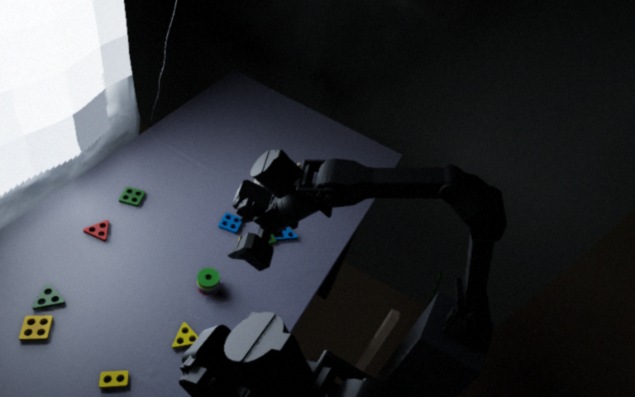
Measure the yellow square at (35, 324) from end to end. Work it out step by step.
Real size ≈ 4.6 cm
Edges: (35, 315), (35, 340)
Size in pixels = 340 - 315 = 25 px
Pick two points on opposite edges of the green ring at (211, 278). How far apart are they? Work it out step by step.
Real size ≈ 5.4 cm
Edges: (208, 267), (208, 295)
Size in pixels = 295 - 267 = 28 px
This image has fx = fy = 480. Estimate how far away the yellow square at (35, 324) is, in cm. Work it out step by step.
Depth = focal length · real size / size in pixels = 480 · 4.6 / 25 = 88.3 cm
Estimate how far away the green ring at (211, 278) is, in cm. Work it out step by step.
Depth = focal length · real size / size in pixels = 480 · 5.4 / 28 = 92.6 cm
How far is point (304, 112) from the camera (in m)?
1.457
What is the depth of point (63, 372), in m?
0.812
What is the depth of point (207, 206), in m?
1.125
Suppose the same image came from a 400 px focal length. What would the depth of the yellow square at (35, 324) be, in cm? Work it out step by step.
Depth = focal length · real size / size in pixels = 400 · 4.6 / 25 = 73.6 cm
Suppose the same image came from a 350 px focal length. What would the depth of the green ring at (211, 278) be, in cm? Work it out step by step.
Depth = focal length · real size / size in pixels = 350 · 5.4 / 28 = 67.5 cm
